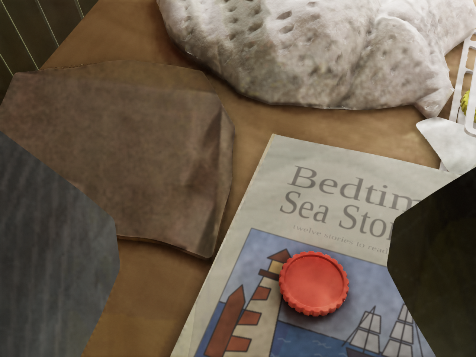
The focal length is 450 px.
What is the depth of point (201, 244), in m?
0.259
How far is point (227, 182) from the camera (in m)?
0.284
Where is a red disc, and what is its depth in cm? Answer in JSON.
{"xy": [314, 285], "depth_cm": 21.7}
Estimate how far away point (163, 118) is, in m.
0.318
